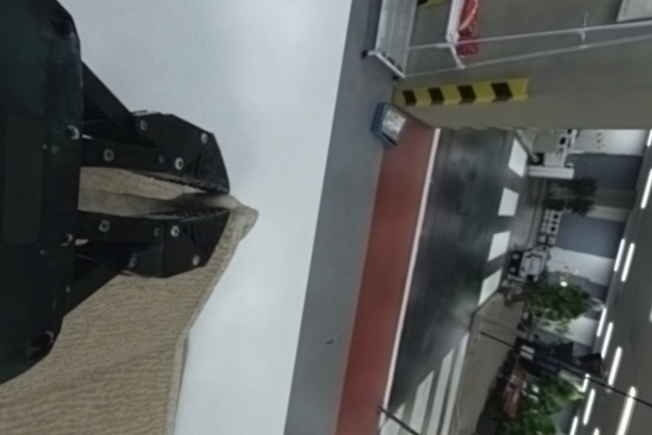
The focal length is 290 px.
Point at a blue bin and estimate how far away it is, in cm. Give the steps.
Pixel: (391, 127)
Edges: (373, 117), (404, 132)
Size in the image = sqrt((404 - 373)^2 + (132 - 117)^2) = 34 px
Real size ≈ 24.3 cm
Depth = focal length * real size / size in the image = 290 * 24.3 / 34 = 207.3 cm
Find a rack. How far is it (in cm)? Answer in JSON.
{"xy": [396, 46], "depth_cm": 182.2}
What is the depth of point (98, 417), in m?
0.263
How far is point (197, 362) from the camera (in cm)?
35.7
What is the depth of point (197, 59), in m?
0.294
